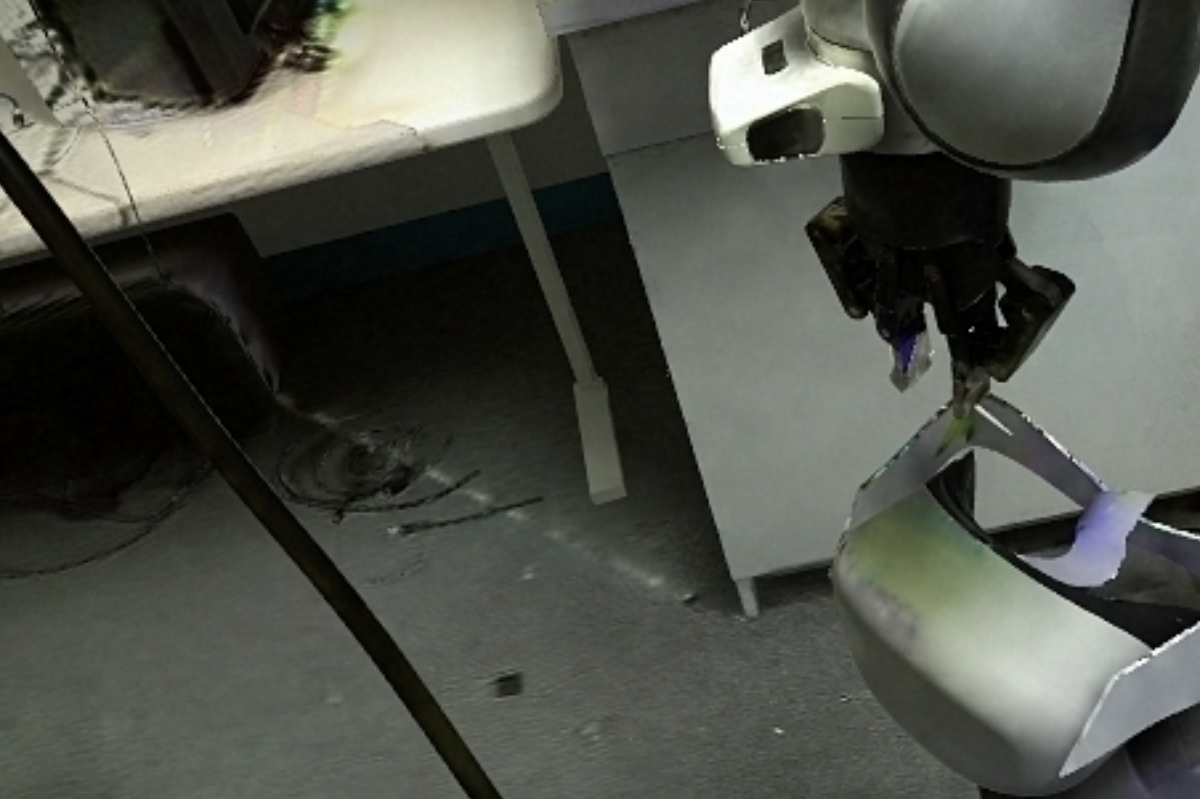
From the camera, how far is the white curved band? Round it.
about 57 cm
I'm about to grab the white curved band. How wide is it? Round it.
about 19 cm
